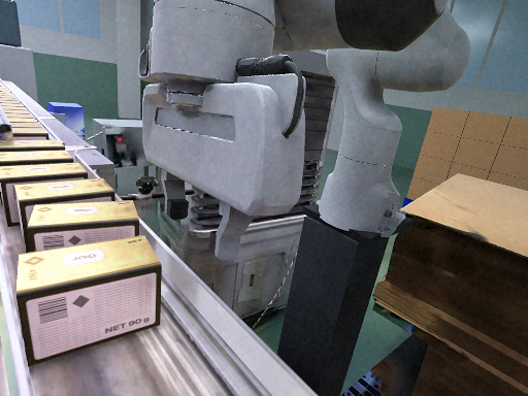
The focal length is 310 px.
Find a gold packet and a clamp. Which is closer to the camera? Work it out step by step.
Gold packet: at (90, 294), depth ~ 28.3 cm
Clamp: at (146, 196), depth ~ 61.3 cm
Depths: 28.3 < 61.3
Answer: gold packet
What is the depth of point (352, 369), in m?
1.412
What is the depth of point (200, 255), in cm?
124.6
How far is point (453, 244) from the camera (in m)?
0.768
